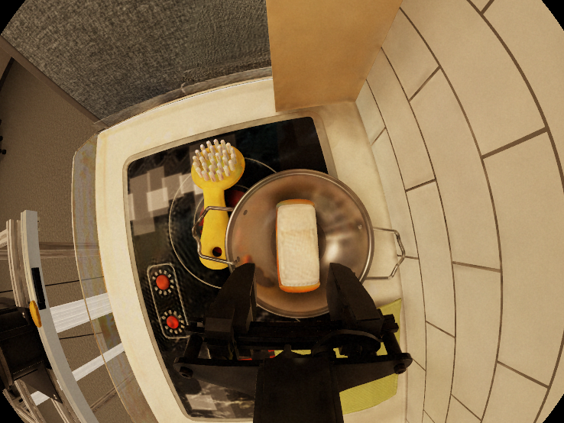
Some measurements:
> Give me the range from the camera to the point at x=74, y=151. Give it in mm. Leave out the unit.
925
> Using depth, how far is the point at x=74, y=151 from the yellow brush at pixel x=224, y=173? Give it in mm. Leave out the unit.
1430
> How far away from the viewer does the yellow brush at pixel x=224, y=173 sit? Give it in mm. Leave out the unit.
164
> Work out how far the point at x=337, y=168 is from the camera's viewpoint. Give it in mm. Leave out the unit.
185
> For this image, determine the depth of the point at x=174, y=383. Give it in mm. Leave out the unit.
161
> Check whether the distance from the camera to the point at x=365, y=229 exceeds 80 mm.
yes
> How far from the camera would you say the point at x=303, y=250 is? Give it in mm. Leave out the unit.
144
